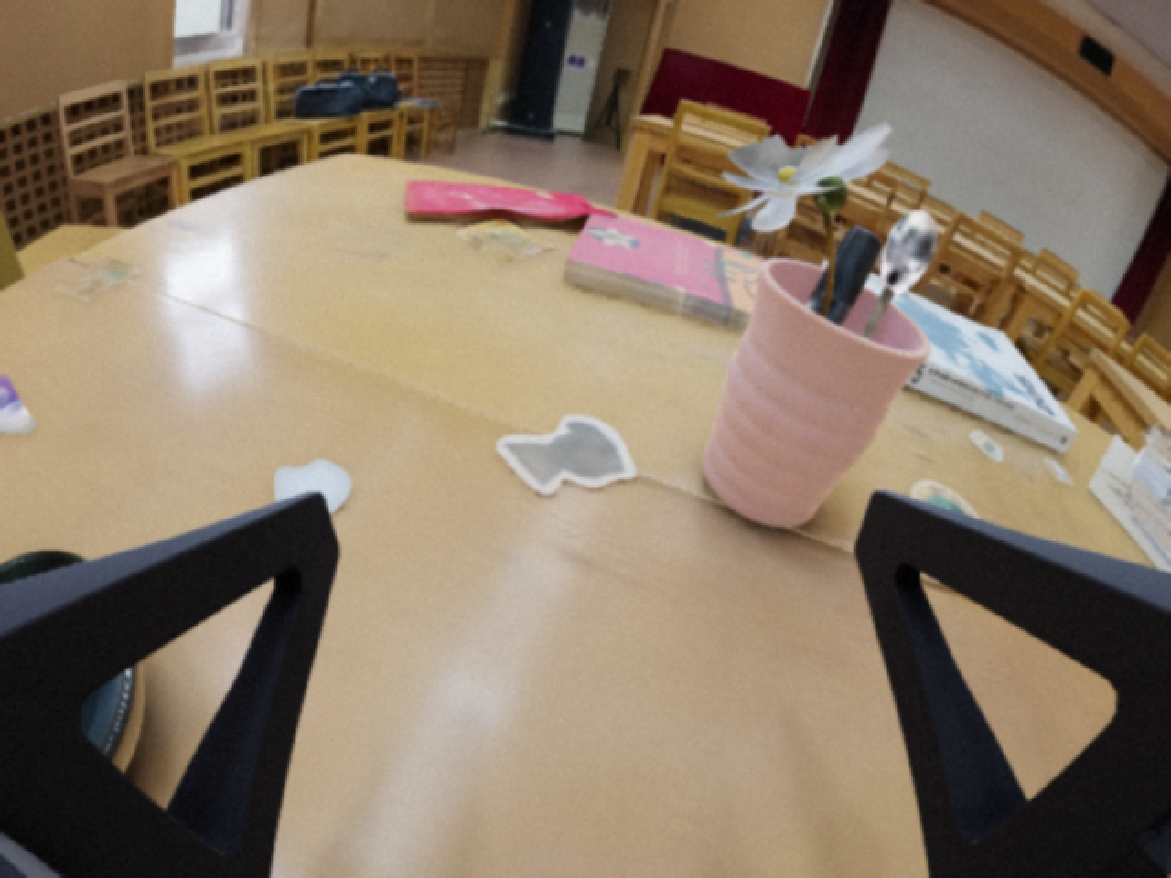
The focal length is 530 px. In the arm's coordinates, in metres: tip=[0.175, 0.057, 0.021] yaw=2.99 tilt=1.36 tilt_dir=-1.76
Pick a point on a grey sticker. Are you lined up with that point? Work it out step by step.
Grey sticker: pixel (544, 460)
Spot straight below the gripper: (534, 717)
Gap right in the picture ≈ -0.004 m
Gap up in the picture ≈ 0.119 m
Picture right, in the arm's axes = (cos(yaw), sin(yaw)) = (cos(2.99), sin(2.99)) = (-0.989, 0.151)
Picture up, in the arm's axes = (-sin(yaw), cos(yaw)) = (-0.151, -0.989)
Move = gap right * picture right + gap up * picture up = -0.004 * (-0.989, 0.151) + 0.119 * (-0.151, -0.989) = (-0.014, -0.118) m
Target = tip + move = (0.175, 0.057) + (-0.014, -0.118) = (0.161, -0.061) m
Distance to move = sqrt((-0.014)^2 + (-0.118)^2) = 0.119 m
Lined up (within 0.02 m)? 0.119 >= 0.02, so no
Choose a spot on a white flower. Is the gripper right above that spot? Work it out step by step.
White flower: pixel (816, 163)
Spot straight below the gripper: (534, 717)
Gap right in the picture ≈ 0.054 m
Gap up in the picture ≈ 0.094 m
Picture right, in the arm's axes = (cos(yaw), sin(yaw)) = (cos(2.99), sin(2.99)) = (-0.989, 0.151)
Picture up, in the arm's axes = (-sin(yaw), cos(yaw)) = (-0.151, -0.989)
Move = gap right * picture right + gap up * picture up = 0.054 * (-0.989, 0.151) + 0.094 * (-0.151, -0.989) = (-0.068, -0.085) m
Target = tip + move = (0.175, 0.057) + (-0.068, -0.085) = (0.107, -0.028) m
Distance to move = sqrt((-0.068)^2 + (-0.085)^2) = 0.109 m
Lined up (within 0.02 m)? 0.109 >= 0.02, so no
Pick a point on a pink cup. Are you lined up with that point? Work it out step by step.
Pink cup: pixel (804, 432)
Spot straight below the gripper: (534, 717)
Gap right in the picture ≈ 0.090 m
Gap up in the picture ≈ 0.092 m
Picture right, in the arm's axes = (cos(yaw), sin(yaw)) = (cos(2.99), sin(2.99)) = (-0.989, 0.151)
Picture up, in the arm's axes = (-sin(yaw), cos(yaw)) = (-0.151, -0.989)
Move = gap right * picture right + gap up * picture up = 0.090 * (-0.989, 0.151) + 0.092 * (-0.151, -0.989) = (-0.103, -0.077) m
Target = tip + move = (0.175, 0.057) + (-0.103, -0.077) = (0.072, -0.020) m
Distance to move = sqrt((-0.103)^2 + (-0.077)^2) = 0.129 m
Lined up (within 0.02 m)? 0.129 >= 0.02, so no
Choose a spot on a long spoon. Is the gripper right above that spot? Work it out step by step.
Long spoon: pixel (897, 258)
Spot straight below the gripper: (534, 717)
Gap right in the picture ≈ 0.138 m
Gap up in the picture ≈ 0.155 m
Picture right, in the arm's axes = (cos(yaw), sin(yaw)) = (cos(2.99), sin(2.99)) = (-0.989, 0.151)
Picture up, in the arm's axes = (-sin(yaw), cos(yaw)) = (-0.151, -0.989)
Move = gap right * picture right + gap up * picture up = 0.138 * (-0.989, 0.151) + 0.155 * (-0.151, -0.989) = (-0.160, -0.132) m
Target = tip + move = (0.175, 0.057) + (-0.160, -0.132) = (0.015, -0.075) m
Distance to move = sqrt((-0.160)^2 + (-0.132)^2) = 0.207 m
Lined up (within 0.02 m)? 0.207 >= 0.02, so no
